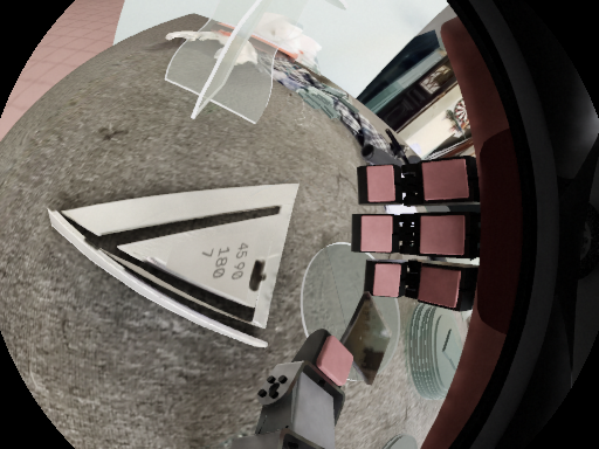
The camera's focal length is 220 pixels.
What depth would a depth sensor at the camera report for the surface at (140,220)? about 14 centimetres
Looking at this photo, what's the depth of the transparent round-topped stand at (245,71)? about 22 centimetres
Can you measure the transparent round-topped stand at (245,71) to the triangular speed square at (208,251)? about 22 centimetres
From where this photo was taken, how far away is the surface at (364,187)? about 14 centimetres
Work out how far the surface at (140,220) is from the surface at (233,339). about 11 centimetres
